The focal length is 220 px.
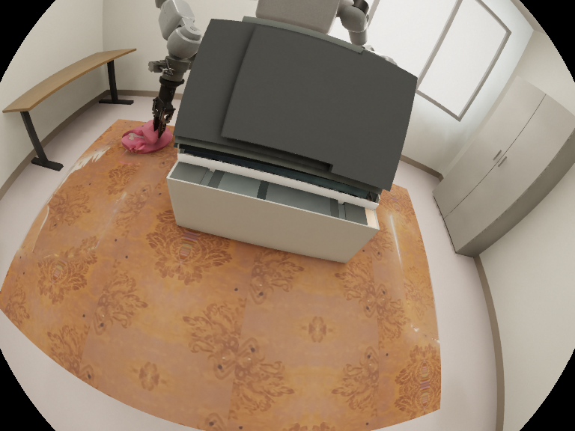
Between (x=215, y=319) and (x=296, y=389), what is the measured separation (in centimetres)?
21.5

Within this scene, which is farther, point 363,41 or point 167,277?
point 363,41

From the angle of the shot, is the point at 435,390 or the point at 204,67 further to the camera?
the point at 435,390

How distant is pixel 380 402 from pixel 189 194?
24.20 inches

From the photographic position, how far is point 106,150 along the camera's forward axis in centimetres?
56.4

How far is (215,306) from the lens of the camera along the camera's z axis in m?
0.40

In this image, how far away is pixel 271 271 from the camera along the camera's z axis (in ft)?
1.58

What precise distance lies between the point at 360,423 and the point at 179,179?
0.63 metres

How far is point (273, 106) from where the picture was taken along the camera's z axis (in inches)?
13.09

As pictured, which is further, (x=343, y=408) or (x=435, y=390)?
(x=435, y=390)

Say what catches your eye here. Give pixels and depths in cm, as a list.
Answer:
- pink cloth (149, 140): 56.8 cm

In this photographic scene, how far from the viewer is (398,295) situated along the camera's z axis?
0.52m

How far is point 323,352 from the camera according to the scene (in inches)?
15.44

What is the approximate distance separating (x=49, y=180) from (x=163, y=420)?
2.09 meters

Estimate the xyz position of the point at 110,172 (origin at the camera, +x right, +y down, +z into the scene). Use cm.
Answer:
(-55.5, -13.5, 51.7)

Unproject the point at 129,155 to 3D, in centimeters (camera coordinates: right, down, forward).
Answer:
(-52.7, -20.2, 57.9)

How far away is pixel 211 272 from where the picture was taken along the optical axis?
44.3 cm

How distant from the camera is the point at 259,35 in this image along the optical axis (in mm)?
290
